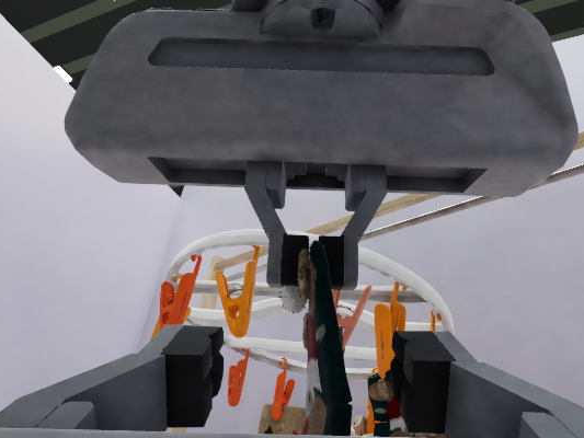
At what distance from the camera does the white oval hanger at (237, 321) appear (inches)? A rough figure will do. 10 inches.
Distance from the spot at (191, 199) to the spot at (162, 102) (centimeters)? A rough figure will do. 90 centimeters.
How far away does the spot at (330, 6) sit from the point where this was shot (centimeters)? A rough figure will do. 13 centimeters.
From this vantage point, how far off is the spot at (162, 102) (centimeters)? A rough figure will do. 13 centimeters.
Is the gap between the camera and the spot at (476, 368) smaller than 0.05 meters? No.
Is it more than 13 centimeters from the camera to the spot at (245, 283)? Yes.
